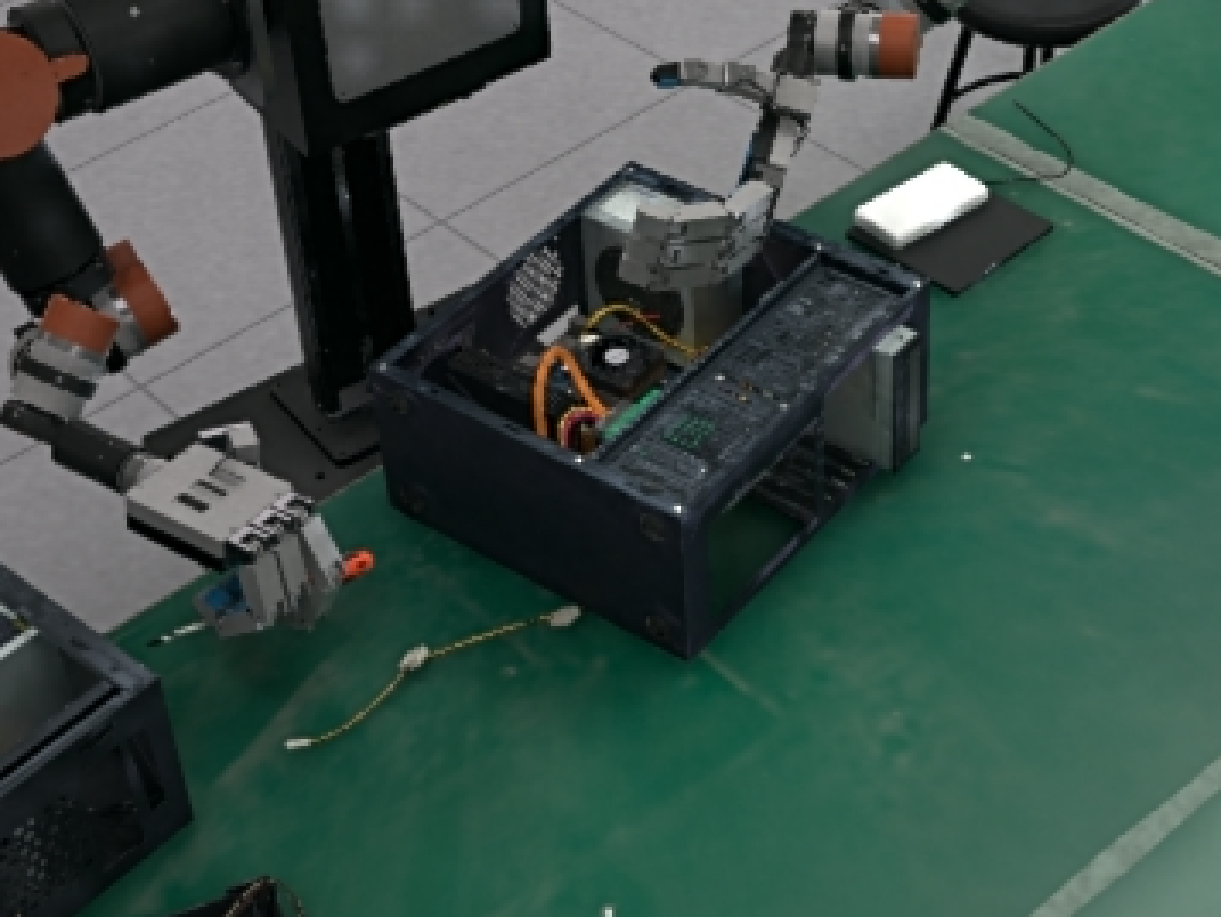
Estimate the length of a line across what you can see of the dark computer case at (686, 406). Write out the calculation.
Physical span ~ 43.6 cm
Edges: (464, 290), (854, 495)
Span in the image = sqrt((854 - 464)**2 + (495 - 290)**2) = 441 px
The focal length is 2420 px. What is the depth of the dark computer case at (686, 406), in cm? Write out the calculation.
Depth = focal length * physical span / span in the image = 2420 * 43.6 / 441 = 239.3 cm
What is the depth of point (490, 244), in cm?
403.3
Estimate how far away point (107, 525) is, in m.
3.533
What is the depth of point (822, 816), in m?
2.072
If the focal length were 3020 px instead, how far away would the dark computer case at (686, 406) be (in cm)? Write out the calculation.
Depth = focal length * physical span / span in the image = 3020 * 43.6 / 441 = 298.6 cm
